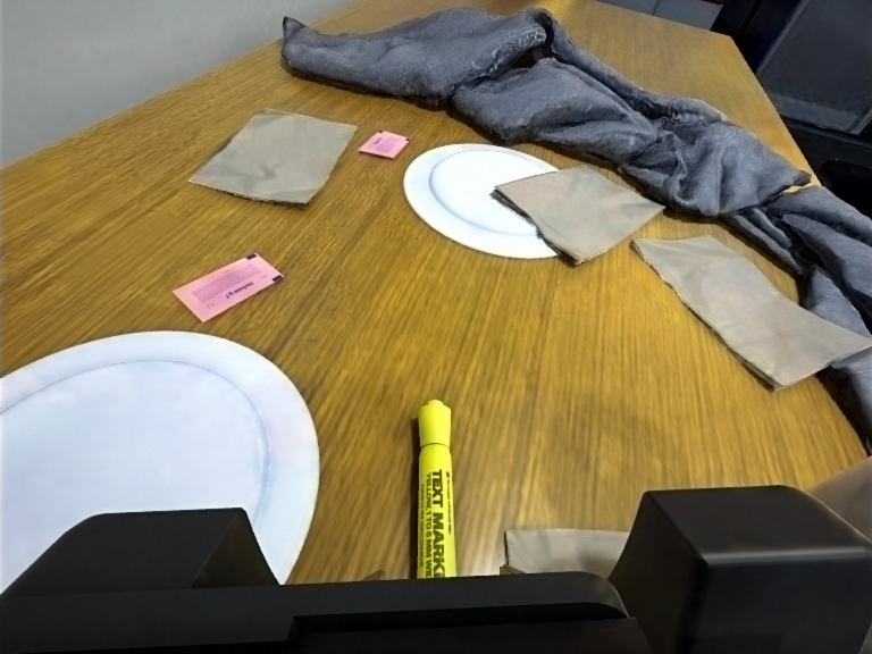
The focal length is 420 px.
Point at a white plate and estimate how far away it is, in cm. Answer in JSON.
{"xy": [458, 181], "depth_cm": 39.2}
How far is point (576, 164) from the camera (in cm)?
47.5
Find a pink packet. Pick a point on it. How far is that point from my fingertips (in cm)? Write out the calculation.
Where the fingertips would meet: pixel (443, 578), depth ≈ 14.4 cm
Pink packet: pixel (232, 279), depth ≈ 28.3 cm
Forward = object depth - fingertip depth = 28.3 - 14.4 = 13.9 cm
Right of the fingertips ≈ -14.1 cm
Down from the fingertips ≈ -11.9 cm
Distance = sqrt(forward^2 + right^2 + down^2) = sqrt(13.9^2 + (-14.1)^2 + (-11.9)^2) = 23.1 cm
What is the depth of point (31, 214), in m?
0.300
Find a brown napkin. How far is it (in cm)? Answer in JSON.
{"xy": [583, 223], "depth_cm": 38.5}
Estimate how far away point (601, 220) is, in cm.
39.6
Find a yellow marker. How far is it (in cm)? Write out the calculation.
Pixel: (437, 539)
Edge pixels: (419, 510), (453, 510)
Span in pixels = 453 - 419 = 34 px
Actual span ≈ 1.6 cm
Depth = focal length * actual span / span in pixels = 420 * 1.6 / 34 = 19.8 cm
